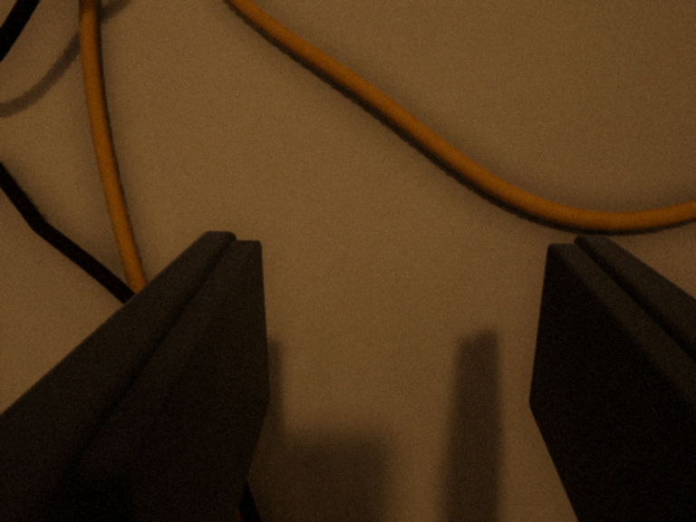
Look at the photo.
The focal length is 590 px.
the black usb cable @ x=26, y=204 depth (from camera) - 12.0 cm
point x=323, y=17 distance from viewpoint - 11.8 cm
estimated 3D distance, the black usb cable @ x=26, y=204 to point x=451, y=336 - 8.9 cm
sensor-to-point x=469, y=474 distance - 11.1 cm
lens-to-point x=662, y=132 distance - 10.8 cm
